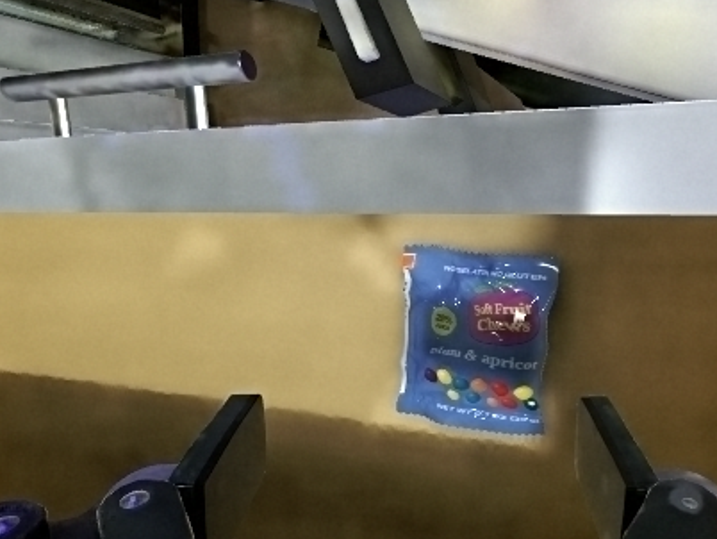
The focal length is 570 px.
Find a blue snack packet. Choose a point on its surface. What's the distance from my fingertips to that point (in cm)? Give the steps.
Where the fingertips would meet: pixel (419, 412), depth ≈ 14.8 cm
Blue snack packet: pixel (473, 354), depth ≈ 24.0 cm
Forward = object depth - fingertip depth = 24.0 - 14.8 = 9.2 cm
Right of the fingertips ≈ 2.0 cm
Down from the fingertips ≈ -0.1 cm
Total distance = √(forward² + right² + down²) = √(9.2² + 2.0² + (-0.1)²) = 9.4 cm
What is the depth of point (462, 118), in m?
0.11
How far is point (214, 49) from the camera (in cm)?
113.8
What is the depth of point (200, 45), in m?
1.15
